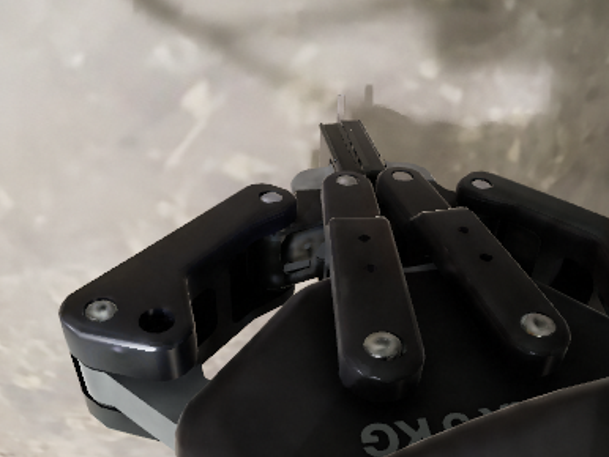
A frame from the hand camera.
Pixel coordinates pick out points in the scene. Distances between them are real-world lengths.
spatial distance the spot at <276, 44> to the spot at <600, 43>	13 cm
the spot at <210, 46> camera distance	18 cm
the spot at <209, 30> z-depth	17 cm
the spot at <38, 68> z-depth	17 cm
